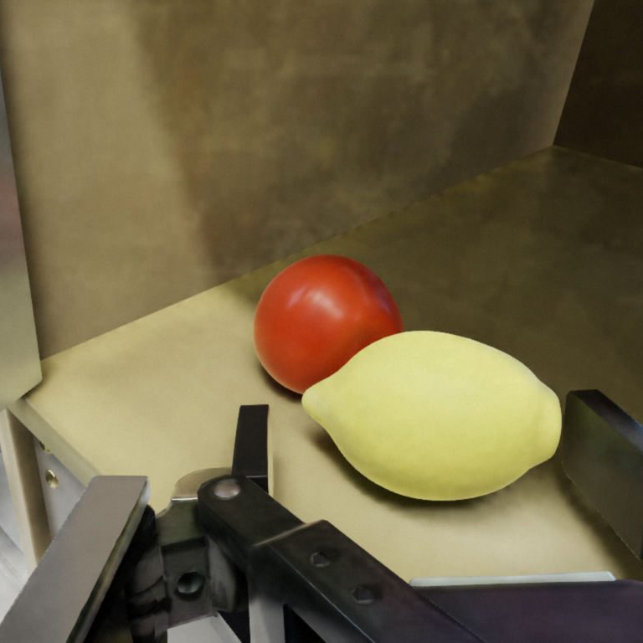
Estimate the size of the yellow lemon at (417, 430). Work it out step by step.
True size ≈ 4.4 cm
Edge pixels: (360, 472), (516, 359)
Size in the image = √((516 − 360)² + (472 − 359)²) = 193 px
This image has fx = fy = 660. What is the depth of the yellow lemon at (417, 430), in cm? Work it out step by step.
Distance from the camera = focal length × true size / size in the image = 660 × 4.4 / 193 = 15.0 cm
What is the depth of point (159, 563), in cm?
11.1
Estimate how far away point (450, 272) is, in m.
0.27
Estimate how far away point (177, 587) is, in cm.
11.6
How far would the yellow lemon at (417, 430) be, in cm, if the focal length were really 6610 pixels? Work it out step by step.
Distance from the camera = focal length × true size / size in the image = 6610 × 4.4 / 193 = 150.7 cm
